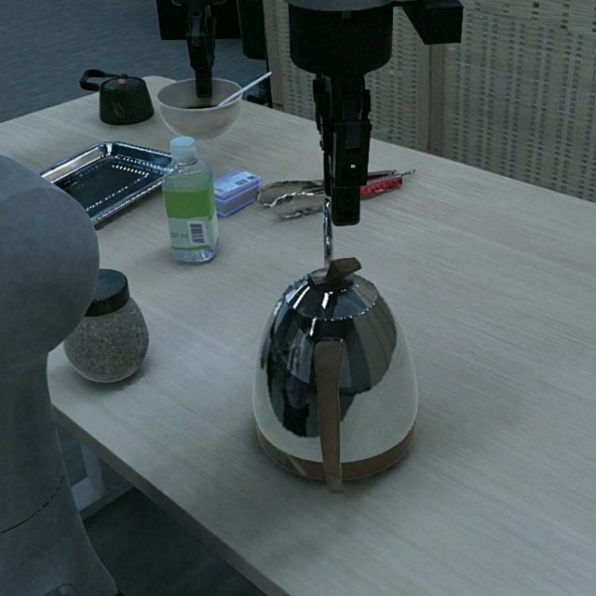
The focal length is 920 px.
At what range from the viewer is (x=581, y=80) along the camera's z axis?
1740 millimetres

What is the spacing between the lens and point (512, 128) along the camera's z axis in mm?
1906

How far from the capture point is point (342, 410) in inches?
30.41

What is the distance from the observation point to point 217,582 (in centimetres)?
164.0

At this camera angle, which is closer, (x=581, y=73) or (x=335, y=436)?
(x=335, y=436)

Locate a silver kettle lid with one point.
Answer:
(342,290)

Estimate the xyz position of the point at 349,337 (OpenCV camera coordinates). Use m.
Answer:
(0.043, 0.033, 0.761)

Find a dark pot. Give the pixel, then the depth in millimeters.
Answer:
(132, 104), 1566 millimeters

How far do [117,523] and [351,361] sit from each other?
1150 mm

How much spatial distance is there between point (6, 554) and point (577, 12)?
4.850ft

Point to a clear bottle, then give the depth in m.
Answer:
(197, 235), 1.135 m

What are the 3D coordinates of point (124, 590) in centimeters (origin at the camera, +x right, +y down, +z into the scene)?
(-30.9, 52.1, 163.4)

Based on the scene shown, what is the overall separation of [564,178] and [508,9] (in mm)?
351

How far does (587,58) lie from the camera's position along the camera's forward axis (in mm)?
1713

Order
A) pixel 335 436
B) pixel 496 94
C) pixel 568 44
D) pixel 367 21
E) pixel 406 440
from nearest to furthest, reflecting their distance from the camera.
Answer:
1. pixel 367 21
2. pixel 335 436
3. pixel 406 440
4. pixel 568 44
5. pixel 496 94

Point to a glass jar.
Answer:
(119, 349)

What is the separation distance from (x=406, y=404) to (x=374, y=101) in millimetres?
1457

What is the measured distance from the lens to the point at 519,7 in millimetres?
1780

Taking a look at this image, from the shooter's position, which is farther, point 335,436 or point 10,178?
point 335,436

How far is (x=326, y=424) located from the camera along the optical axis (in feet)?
2.383

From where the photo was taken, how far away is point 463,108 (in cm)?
197.8
